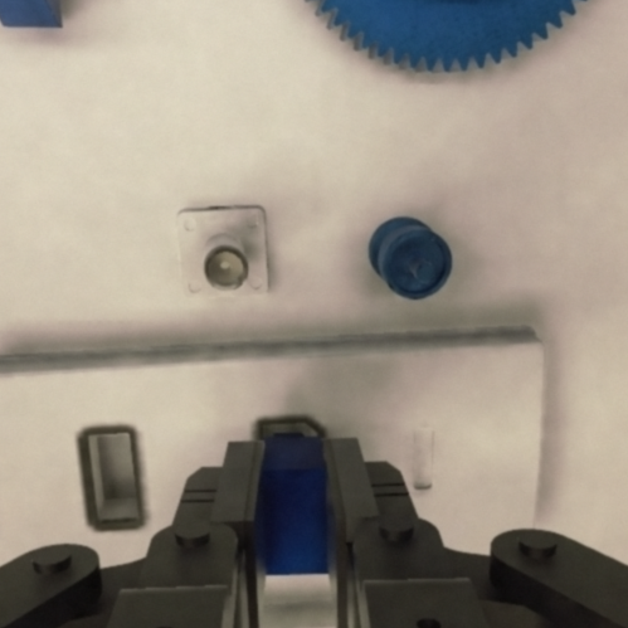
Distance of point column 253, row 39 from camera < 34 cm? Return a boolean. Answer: true
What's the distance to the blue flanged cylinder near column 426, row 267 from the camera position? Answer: 14.9 cm
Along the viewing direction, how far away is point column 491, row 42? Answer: 15.2 cm
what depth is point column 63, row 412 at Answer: 16.1 cm
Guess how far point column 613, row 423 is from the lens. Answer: 18.6 cm
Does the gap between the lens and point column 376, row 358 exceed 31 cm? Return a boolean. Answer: false
